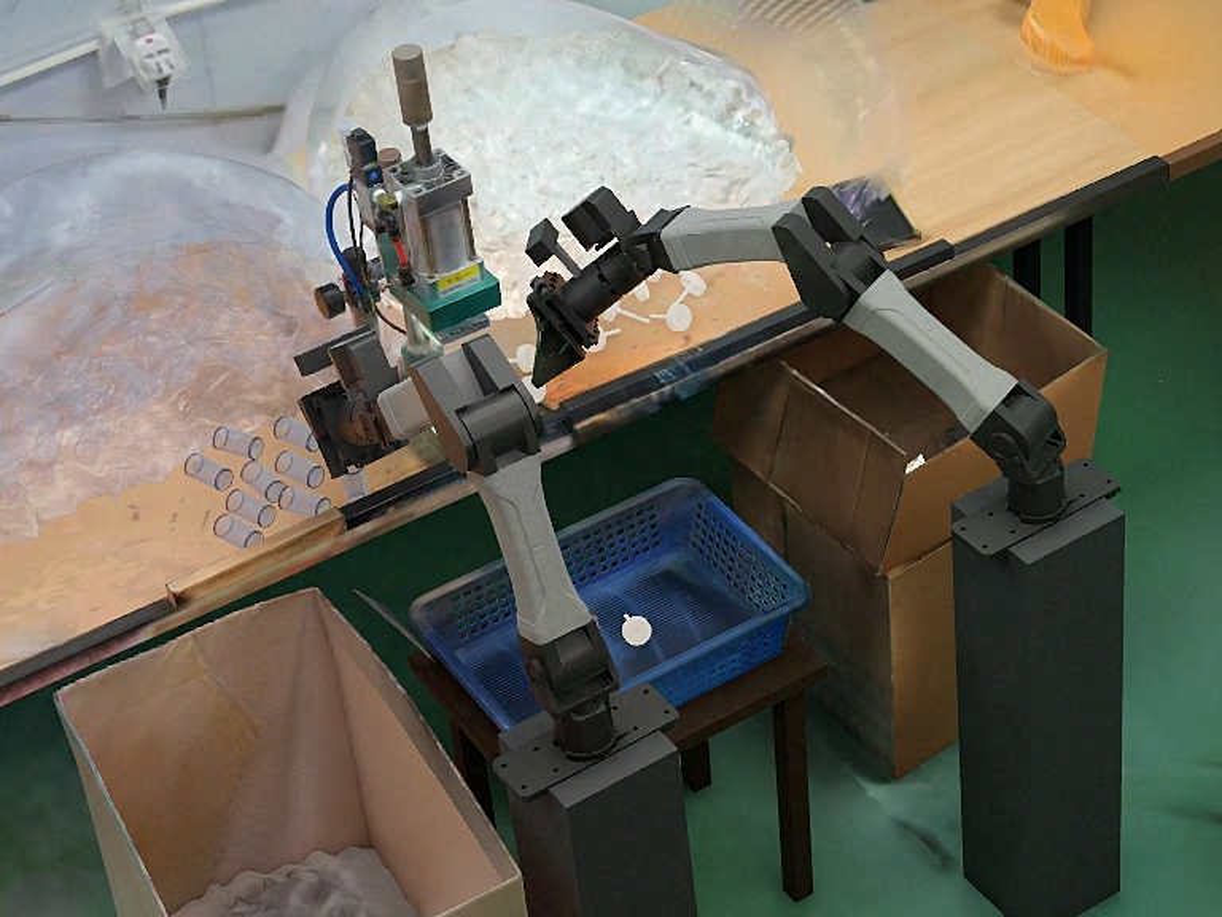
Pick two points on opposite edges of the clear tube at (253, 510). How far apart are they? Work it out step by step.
True size ≈ 6.2 cm
Opposite edges: (227, 497), (273, 520)
Size in pixels = √((273 − 227)² + (520 − 497)²) = 51 px
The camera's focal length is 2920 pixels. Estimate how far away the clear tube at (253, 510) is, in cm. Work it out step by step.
Depth = focal length × true size / size in pixels = 2920 × 6.2 / 51 = 355.0 cm
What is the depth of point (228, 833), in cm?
358.5
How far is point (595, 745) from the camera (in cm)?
307.0
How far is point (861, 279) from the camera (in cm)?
327.6
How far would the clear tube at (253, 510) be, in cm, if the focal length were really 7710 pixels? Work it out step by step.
Depth = focal length × true size / size in pixels = 7710 × 6.2 / 51 = 937.3 cm
